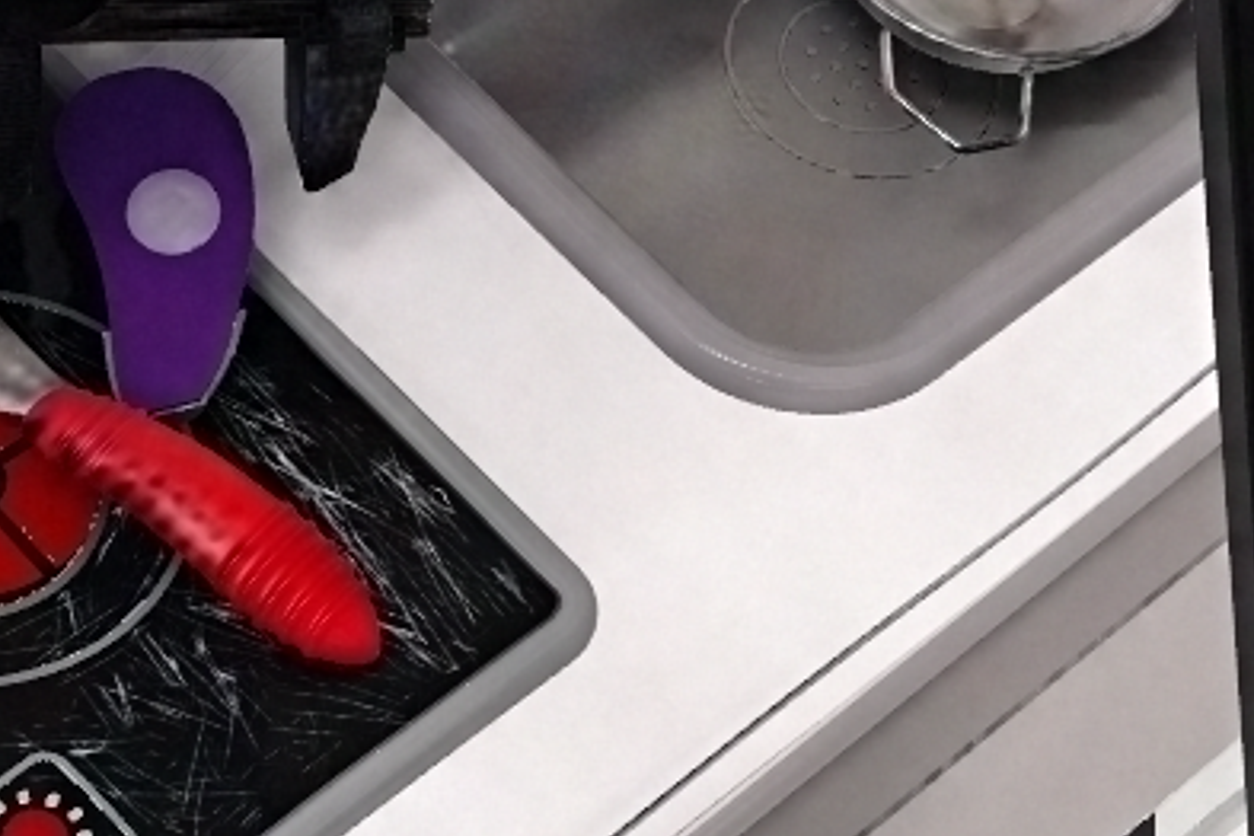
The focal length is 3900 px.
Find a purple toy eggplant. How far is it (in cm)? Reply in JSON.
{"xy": [154, 129], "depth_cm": 78.4}
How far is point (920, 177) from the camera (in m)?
0.91
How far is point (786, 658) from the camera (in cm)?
77.2
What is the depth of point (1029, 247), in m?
0.82
